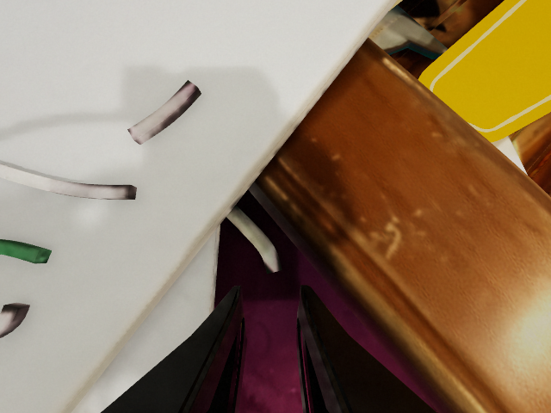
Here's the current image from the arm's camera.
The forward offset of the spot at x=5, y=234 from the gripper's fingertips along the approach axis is 0.021 m.
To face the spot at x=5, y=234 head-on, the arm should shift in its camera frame up.
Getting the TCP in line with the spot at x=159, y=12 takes 0.060 m left and 0.122 m up.
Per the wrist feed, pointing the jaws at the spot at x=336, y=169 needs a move up.
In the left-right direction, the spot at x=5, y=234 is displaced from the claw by 0.122 m left.
